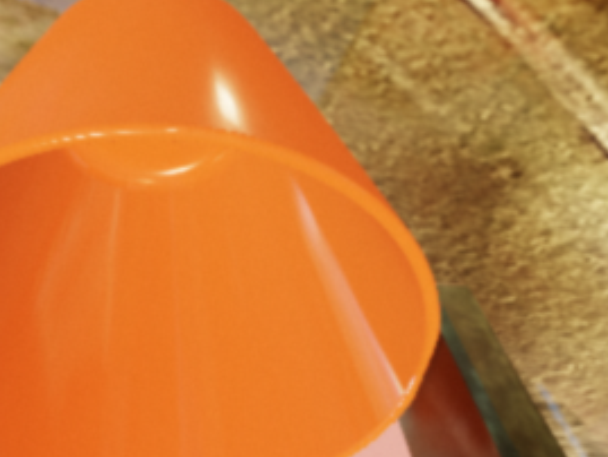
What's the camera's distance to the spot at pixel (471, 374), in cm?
The spot at pixel (471, 374) sits about 7.8 centimetres away.
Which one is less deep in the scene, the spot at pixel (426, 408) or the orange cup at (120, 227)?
The spot at pixel (426, 408).
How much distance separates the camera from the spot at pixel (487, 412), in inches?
Looks like 2.9 inches.
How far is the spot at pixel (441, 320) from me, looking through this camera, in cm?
Looks like 8.4 centimetres.
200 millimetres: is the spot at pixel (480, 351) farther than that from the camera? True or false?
False.
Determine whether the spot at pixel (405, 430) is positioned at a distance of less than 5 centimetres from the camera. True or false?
False.
